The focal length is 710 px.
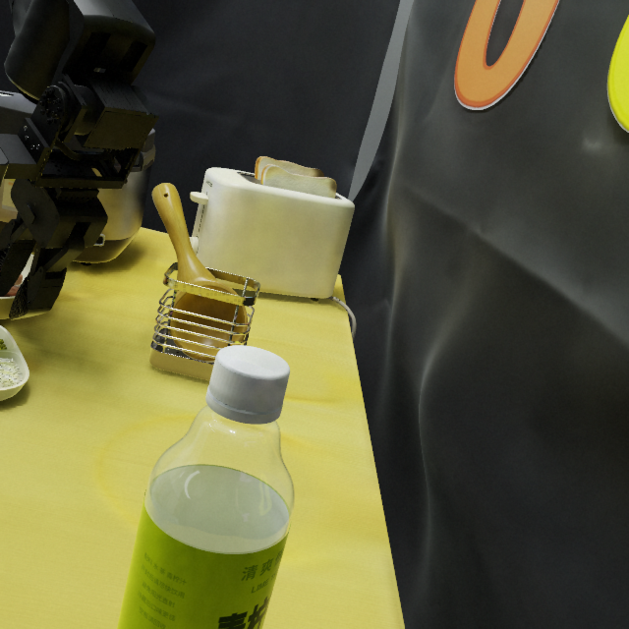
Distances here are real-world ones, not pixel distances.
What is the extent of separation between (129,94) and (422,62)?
82.5cm

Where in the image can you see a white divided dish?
(17, 357)

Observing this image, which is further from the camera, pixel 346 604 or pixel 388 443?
pixel 388 443

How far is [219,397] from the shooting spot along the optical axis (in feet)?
0.917

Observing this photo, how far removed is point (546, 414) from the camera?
0.708m

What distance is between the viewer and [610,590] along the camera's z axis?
1.853 feet

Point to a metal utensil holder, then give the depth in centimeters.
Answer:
(161, 355), 75.6 centimeters

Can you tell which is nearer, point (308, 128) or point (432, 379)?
point (432, 379)

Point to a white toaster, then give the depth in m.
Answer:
(235,204), 1.028 m

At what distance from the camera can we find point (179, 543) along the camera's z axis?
279 millimetres

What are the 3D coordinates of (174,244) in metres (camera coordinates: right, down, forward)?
(-0.154, -0.077, 0.786)

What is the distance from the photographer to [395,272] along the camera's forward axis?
4.272ft

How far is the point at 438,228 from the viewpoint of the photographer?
1.095m

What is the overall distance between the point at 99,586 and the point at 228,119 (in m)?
1.391

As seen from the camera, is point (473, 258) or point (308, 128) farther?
point (308, 128)

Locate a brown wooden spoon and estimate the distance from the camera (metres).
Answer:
[168,200], 0.787 metres

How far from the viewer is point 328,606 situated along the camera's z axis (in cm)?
48.5

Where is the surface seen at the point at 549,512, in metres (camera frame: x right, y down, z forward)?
(0.218, 0.184, 0.663)

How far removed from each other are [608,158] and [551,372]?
234mm

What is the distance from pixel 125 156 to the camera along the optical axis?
27.33 inches

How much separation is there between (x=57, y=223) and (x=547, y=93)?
0.634 metres
